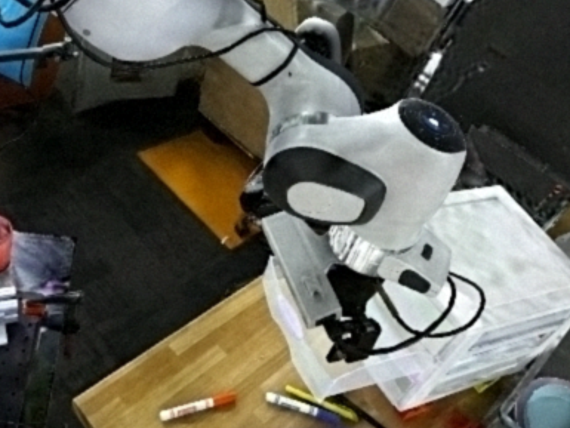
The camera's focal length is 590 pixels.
<question>Can you tell if the point at x=526, y=2 is more than 4 metres away from the camera? Reply YES or NO.</question>
<answer>NO</answer>
<question>Can you tell if the point at x=83, y=316 is more than 3 metres away from the camera? Reply YES or NO.</question>
<answer>NO</answer>
<question>Can you tell if the point at x=187, y=231 is more than 5 metres away from the camera? Reply YES or NO.</question>
<answer>NO</answer>
<question>Can you tell if the point at x=54, y=73 is more than 1.1 metres away from the camera? Reply YES or NO.</question>
<answer>YES</answer>
<question>Can you tell if the point at x=424, y=5 is more than 4.3 metres away from the camera? Reply YES or NO.</question>
<answer>NO</answer>
<question>Can you tell if the point at x=67, y=230 is more than 4 metres away from the camera? Reply YES or NO.</question>
<answer>NO</answer>
<question>Depth reading at the point at x=117, y=394?</question>
<answer>approximately 1.00 metres</answer>
